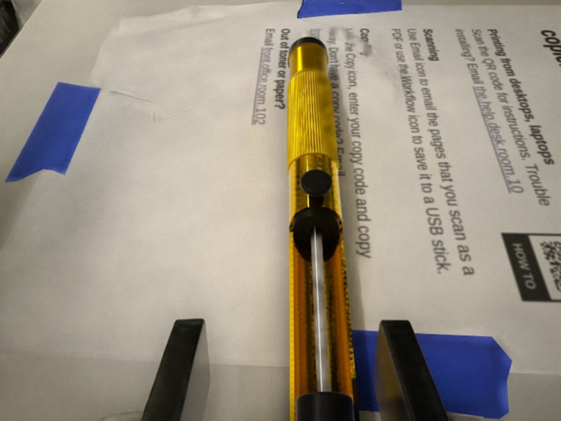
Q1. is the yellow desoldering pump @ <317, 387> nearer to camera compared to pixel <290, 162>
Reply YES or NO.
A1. YES

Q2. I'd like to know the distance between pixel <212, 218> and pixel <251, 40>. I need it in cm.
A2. 12.3

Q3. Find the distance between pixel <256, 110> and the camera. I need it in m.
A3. 0.207

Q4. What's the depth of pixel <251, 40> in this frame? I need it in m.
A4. 0.244

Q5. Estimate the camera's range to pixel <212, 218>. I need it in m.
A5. 0.170

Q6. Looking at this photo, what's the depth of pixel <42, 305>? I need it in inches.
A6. 5.9

